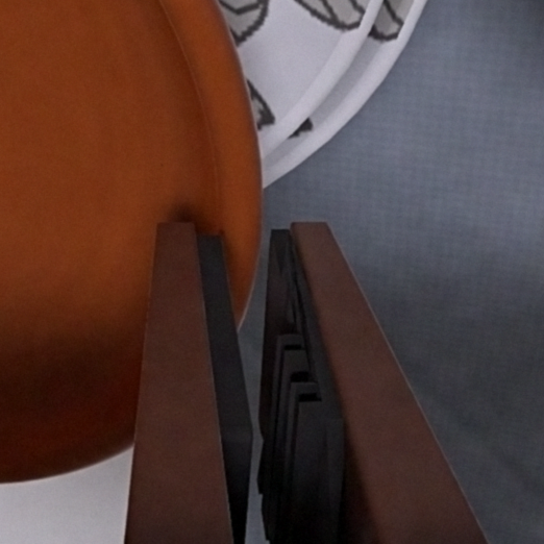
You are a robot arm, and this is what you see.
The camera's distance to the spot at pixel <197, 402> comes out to 10.0 cm.
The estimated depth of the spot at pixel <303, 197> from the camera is 22.6 cm.
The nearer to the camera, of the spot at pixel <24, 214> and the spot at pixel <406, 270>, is the spot at pixel <24, 214>.
